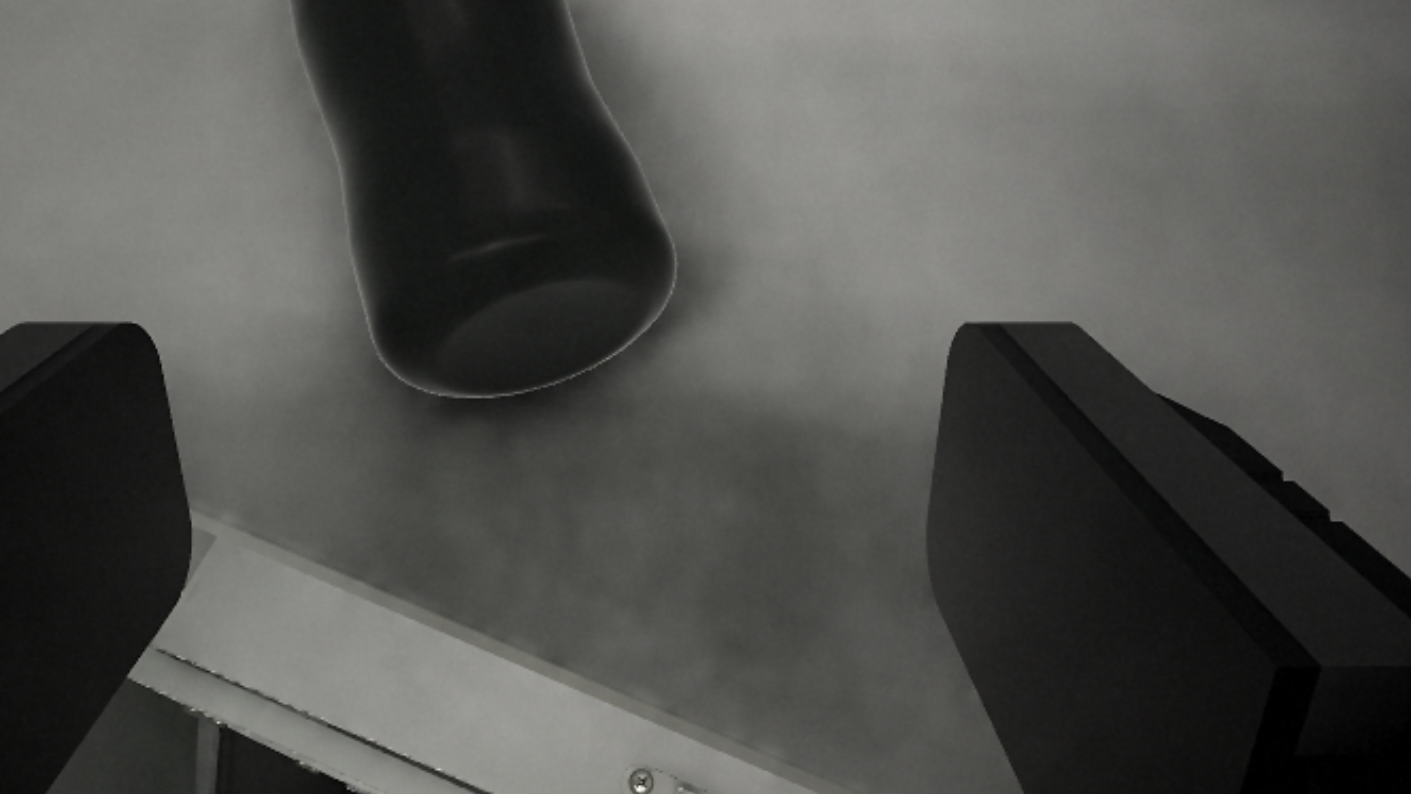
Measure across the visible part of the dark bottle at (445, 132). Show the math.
True size ≈ 2.7 cm
Edges: (336, 160), (599, 93)
Size in the image = √((599 − 336)² + (160 − 93)²) = 271 px
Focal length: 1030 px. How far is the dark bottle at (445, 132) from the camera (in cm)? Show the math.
Distance from the camera = focal length × true size / size in the image = 1030 × 2.7 / 271 = 10.3 cm
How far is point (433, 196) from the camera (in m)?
0.091
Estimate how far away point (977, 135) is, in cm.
13.9
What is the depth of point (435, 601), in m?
0.104
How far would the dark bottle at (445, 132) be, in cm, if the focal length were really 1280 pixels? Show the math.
Distance from the camera = focal length × true size / size in the image = 1280 × 2.7 / 271 = 12.8 cm
